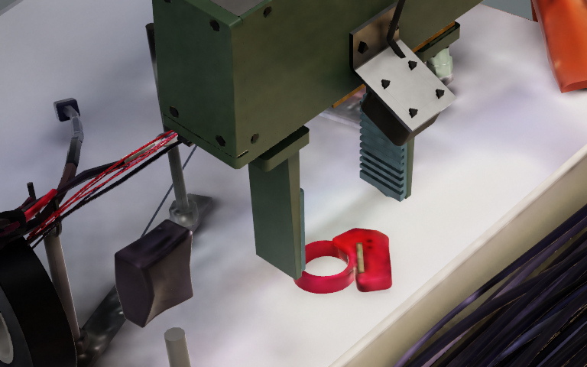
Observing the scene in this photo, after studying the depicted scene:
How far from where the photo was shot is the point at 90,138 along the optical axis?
1.122 meters

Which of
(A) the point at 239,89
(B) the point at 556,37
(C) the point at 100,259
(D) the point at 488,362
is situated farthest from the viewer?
(B) the point at 556,37

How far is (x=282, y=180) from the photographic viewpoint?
945 mm

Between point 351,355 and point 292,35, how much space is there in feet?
0.421

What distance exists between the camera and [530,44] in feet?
3.752

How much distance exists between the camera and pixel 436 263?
101.3cm

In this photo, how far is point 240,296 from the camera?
1.010 meters

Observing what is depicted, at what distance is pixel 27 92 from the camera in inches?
45.74

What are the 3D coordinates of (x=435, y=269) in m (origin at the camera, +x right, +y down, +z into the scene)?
(0.062, 0.037, 1.009)

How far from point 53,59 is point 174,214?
0.564 ft

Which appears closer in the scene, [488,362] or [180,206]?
[488,362]

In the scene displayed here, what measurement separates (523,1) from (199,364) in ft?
5.829

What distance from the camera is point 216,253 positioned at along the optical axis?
1037 mm

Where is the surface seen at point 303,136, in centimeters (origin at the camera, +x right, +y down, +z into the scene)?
(0.4, -1.9, 92.1)

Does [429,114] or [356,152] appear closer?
[429,114]

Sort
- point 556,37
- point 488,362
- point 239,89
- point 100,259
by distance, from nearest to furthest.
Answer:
point 239,89 < point 488,362 < point 100,259 < point 556,37

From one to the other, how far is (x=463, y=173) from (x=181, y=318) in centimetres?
15.4

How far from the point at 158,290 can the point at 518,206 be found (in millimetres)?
170

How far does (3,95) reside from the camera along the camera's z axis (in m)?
1.162

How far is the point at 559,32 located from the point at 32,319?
328 mm

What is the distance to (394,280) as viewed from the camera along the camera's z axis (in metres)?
1.007

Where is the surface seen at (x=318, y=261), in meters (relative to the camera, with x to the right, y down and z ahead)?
(0.011, 0.034, 1.023)
